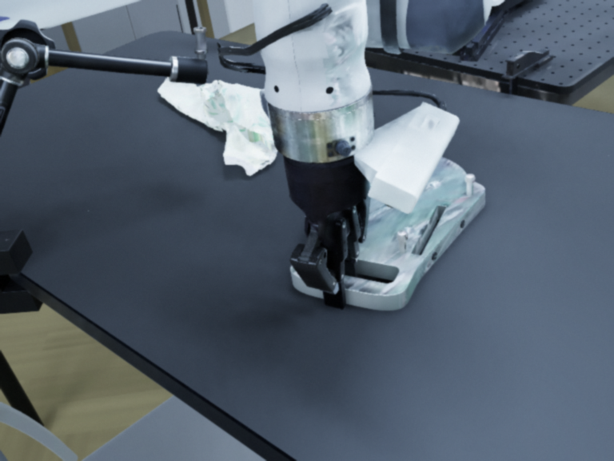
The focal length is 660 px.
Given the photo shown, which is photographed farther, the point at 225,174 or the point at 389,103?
the point at 389,103

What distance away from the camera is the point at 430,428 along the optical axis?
531 millimetres

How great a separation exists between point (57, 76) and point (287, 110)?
992 mm

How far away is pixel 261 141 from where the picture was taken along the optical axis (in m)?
0.987

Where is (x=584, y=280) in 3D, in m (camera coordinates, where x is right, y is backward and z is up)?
(0.274, -0.650, -0.049)

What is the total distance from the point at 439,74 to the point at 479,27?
602 millimetres

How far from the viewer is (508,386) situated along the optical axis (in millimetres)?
555

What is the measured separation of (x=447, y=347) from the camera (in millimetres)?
600

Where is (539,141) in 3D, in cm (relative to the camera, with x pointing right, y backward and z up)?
(31.3, -88.4, 12.0)

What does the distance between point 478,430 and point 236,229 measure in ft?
1.288

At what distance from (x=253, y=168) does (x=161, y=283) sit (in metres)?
0.242

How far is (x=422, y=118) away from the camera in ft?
1.876

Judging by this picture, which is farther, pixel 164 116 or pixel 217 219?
pixel 164 116

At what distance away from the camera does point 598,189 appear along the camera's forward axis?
0.775 meters

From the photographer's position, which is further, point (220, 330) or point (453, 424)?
point (220, 330)

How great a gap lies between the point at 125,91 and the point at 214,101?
0.879 feet

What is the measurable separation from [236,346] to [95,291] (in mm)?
201

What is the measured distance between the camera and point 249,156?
933 millimetres

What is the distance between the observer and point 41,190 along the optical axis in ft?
3.118

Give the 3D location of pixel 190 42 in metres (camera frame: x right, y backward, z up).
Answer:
(-0.251, -1.416, 0.404)

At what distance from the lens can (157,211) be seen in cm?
86.0

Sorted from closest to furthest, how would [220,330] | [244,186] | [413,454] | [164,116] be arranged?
1. [413,454]
2. [220,330]
3. [244,186]
4. [164,116]

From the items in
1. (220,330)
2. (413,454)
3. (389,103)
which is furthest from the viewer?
(389,103)
